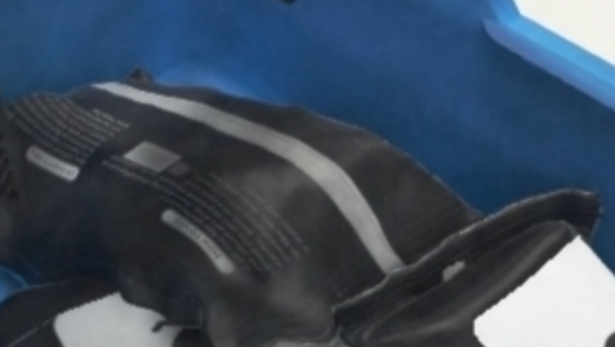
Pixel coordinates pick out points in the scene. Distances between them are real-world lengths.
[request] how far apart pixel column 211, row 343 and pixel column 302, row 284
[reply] 0.027 m.
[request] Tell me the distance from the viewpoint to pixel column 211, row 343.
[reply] 0.210 m.
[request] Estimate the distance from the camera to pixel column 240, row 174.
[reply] 0.237 m.
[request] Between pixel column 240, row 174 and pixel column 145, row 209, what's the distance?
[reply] 0.027 m.
